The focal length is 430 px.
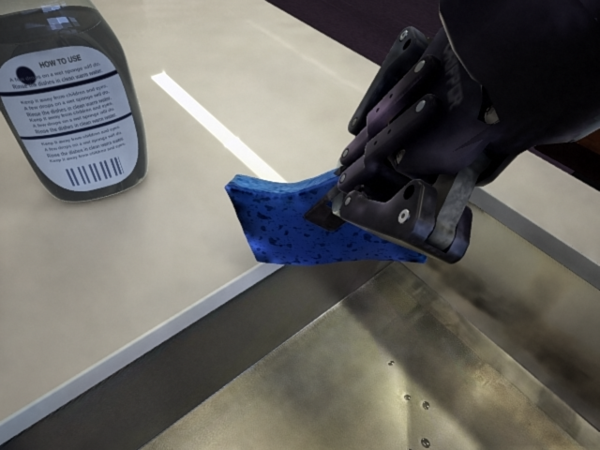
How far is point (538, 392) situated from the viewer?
43.3cm

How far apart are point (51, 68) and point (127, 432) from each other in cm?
27.6

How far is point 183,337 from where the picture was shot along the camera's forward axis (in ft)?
1.03

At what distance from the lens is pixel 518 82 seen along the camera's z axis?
128 mm

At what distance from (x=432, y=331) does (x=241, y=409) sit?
219mm

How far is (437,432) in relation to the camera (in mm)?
408

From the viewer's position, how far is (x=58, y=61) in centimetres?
27.1

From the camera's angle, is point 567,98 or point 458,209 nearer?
point 567,98

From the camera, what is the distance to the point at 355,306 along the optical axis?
1.604 feet

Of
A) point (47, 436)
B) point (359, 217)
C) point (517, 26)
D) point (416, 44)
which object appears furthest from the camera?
point (47, 436)

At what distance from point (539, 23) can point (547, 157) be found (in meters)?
1.98

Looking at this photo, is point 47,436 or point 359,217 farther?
point 47,436

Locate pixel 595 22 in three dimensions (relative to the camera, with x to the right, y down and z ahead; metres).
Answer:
(0.076, -0.052, 0.111)

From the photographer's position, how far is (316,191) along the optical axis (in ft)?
0.75

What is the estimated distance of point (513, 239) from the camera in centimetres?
38.6

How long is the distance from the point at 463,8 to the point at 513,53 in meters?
0.02

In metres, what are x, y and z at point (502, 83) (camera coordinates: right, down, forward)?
(0.061, -0.042, 0.130)

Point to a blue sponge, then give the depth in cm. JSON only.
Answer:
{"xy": [268, 212], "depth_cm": 24.9}
